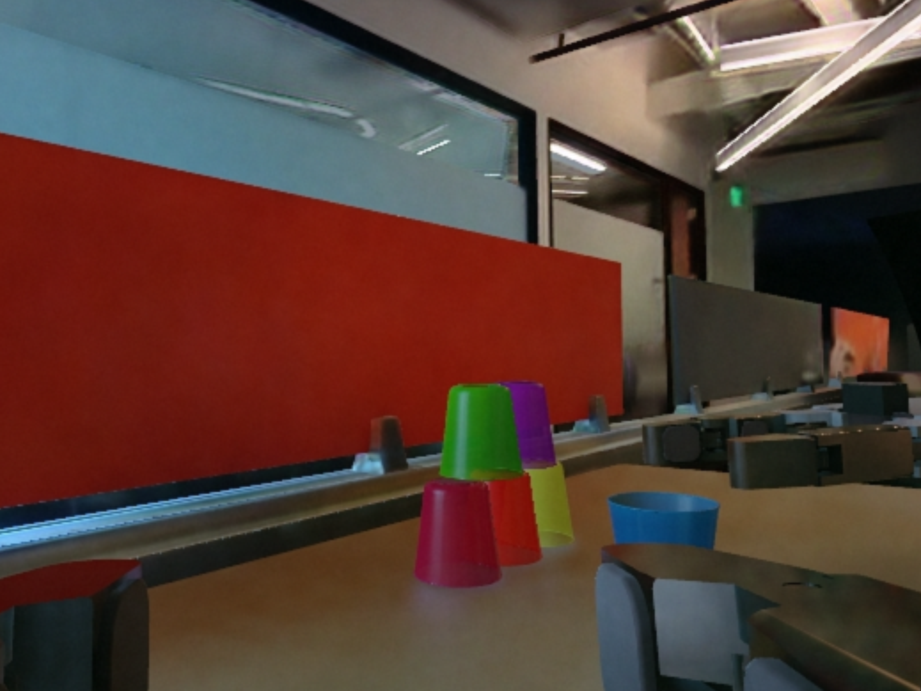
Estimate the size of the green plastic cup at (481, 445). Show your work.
True span ≈ 8.7 cm
Edges: (481, 383), (481, 481)
Apparent span = 481 - 383 = 98 px
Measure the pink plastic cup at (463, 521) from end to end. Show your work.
True span ≈ 9.1 cm
Edges: (456, 587), (468, 479)
Apparent span = √((468 - 456)² + (587 - 479)²) = 109 px
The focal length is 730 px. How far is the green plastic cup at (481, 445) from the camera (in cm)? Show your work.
Depth = focal length × true span / apparent span = 730 × 8.7 / 98 = 64.8 cm
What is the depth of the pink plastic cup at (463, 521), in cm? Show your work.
Depth = focal length × true span / apparent span = 730 × 9.1 / 109 = 60.9 cm
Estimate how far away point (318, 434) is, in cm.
86.3
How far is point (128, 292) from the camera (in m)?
0.688
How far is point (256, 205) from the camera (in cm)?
80.2
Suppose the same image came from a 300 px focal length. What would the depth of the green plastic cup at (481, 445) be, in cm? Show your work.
Depth = focal length × true span / apparent span = 300 × 8.7 / 98 = 26.6 cm
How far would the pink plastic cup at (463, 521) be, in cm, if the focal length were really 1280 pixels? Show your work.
Depth = focal length × true span / apparent span = 1280 × 9.1 / 109 = 106.9 cm
